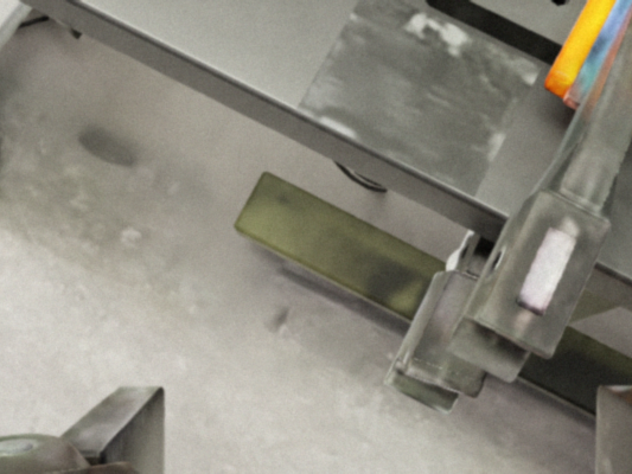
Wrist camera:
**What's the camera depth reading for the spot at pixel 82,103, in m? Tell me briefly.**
It's 1.088 m away.

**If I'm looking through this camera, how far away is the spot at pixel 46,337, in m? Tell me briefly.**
I'd say 1.031 m.

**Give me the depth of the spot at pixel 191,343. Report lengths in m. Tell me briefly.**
About 1.031 m from the camera.

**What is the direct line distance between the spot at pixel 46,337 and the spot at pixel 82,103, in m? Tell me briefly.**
Looks like 0.279 m.

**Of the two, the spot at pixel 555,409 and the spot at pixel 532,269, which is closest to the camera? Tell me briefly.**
The spot at pixel 532,269 is nearer.

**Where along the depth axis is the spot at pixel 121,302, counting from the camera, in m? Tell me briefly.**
1.040 m or so.

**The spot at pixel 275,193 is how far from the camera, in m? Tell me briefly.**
Depth: 0.964 m.

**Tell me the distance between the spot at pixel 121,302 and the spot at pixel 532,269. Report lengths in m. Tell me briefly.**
I'd say 0.897 m.

